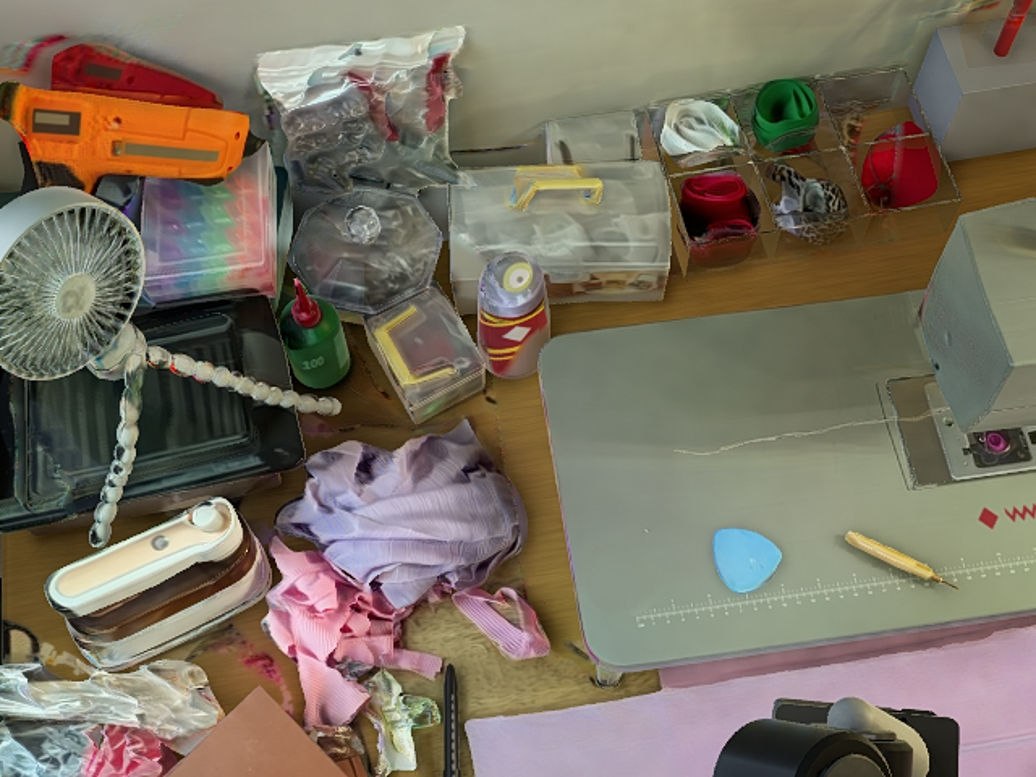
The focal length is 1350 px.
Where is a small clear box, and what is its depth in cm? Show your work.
Pixel: (437, 350)
Edges: (399, 304), (455, 402)
Apparent size = sqrt((455 - 399)**2 + (402 - 304)**2) = 113 px
Physical size ~ 9.0 cm
Distance from the camera = focal length * physical size / apparent size = 1350 * 9.0 / 113 = 107.5 cm
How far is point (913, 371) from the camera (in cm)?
99.6
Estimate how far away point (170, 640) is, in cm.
98.7
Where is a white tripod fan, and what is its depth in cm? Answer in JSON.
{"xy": [68, 245], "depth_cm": 83.7}
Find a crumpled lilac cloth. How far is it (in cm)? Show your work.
Pixel: (449, 538)
Edges: (313, 542), (514, 485)
Apparent size = sqrt((514 - 313)**2 + (542 - 485)**2) = 209 px
Physical size ~ 16.4 cm
Distance from the camera = focal length * physical size / apparent size = 1350 * 16.4 / 209 = 105.9 cm
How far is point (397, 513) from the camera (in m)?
0.98
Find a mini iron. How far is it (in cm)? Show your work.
Pixel: (135, 601)
Edges: (68, 630), (258, 540)
Apparent size = sqrt((258 - 68)**2 + (630 - 540)**2) = 210 px
Physical size ~ 14.3 cm
Distance from the camera = focal length * physical size / apparent size = 1350 * 14.3 / 210 = 91.9 cm
